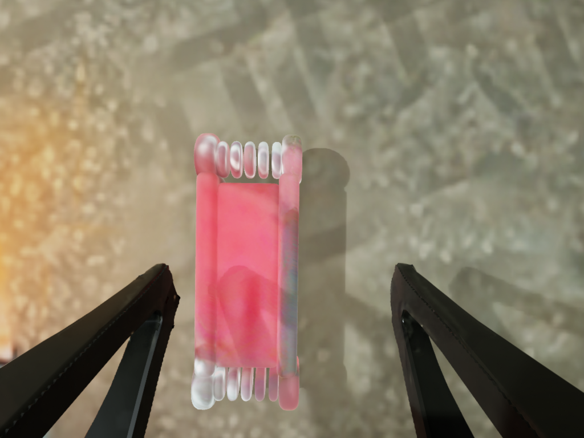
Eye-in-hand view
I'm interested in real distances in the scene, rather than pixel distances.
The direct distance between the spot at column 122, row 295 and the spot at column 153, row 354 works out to 2 cm.
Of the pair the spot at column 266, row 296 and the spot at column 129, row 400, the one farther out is the spot at column 266, row 296.
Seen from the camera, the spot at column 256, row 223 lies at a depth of 12 cm.
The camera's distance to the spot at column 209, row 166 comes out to 12 cm.
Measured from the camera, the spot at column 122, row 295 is 8 cm away.
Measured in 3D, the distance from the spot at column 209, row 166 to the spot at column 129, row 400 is 8 cm.
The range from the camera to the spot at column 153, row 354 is 9 cm.
